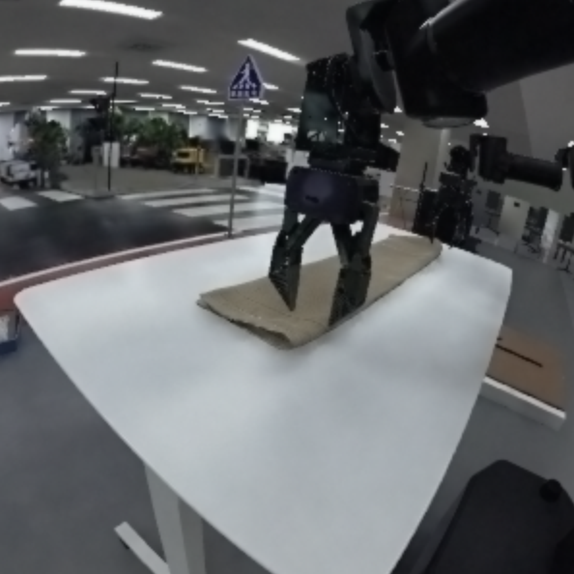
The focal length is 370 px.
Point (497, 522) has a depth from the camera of 64.0 cm.
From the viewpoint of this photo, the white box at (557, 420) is 142.3 cm away.
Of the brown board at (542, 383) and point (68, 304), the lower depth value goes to point (68, 304).
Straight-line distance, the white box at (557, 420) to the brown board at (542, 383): 27.7 cm.
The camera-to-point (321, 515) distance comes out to 21.3 cm.
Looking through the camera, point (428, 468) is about 26.1 cm away.
